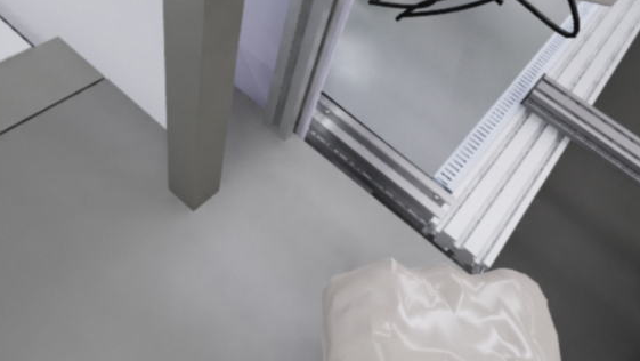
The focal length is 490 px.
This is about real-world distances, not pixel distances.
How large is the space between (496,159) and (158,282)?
484 millimetres

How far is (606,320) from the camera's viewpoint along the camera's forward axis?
150.7 centimetres

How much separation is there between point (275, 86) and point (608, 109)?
2.014 metres

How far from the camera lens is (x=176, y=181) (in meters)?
0.509

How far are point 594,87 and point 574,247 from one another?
0.940 m

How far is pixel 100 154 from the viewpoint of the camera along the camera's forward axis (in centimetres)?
54.0

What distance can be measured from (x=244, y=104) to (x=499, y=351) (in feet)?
1.398

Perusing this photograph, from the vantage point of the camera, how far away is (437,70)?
76.7 centimetres

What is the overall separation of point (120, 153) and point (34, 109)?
4.49 inches

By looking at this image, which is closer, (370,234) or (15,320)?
(15,320)

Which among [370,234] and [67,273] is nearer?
[67,273]

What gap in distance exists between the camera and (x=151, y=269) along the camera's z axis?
485 millimetres

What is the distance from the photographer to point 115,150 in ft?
1.796

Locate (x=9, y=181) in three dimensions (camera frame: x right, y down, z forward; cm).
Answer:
(-32.1, 0.1, 49.8)

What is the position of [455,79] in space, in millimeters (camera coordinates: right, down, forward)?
(213, -159, 765)

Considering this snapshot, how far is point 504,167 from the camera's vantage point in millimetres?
690

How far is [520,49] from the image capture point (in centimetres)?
85.0

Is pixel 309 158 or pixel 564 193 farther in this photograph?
pixel 564 193

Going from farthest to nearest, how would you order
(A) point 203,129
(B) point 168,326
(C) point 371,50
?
(C) point 371,50 > (B) point 168,326 > (A) point 203,129

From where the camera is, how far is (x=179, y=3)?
1.061 feet

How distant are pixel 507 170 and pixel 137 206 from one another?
49.1cm

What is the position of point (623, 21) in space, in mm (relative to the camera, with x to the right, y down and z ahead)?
(616, -323, 991)

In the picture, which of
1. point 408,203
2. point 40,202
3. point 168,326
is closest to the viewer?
point 168,326
